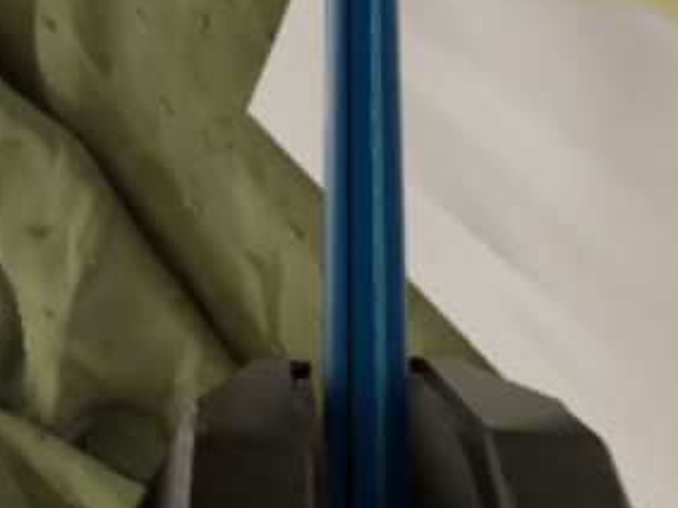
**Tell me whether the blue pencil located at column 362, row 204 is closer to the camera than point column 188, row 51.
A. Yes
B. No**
A. Yes

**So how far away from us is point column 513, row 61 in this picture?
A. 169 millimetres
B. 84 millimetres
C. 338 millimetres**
A. 169 millimetres

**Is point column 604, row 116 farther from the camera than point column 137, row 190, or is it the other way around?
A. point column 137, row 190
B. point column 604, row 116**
A. point column 137, row 190

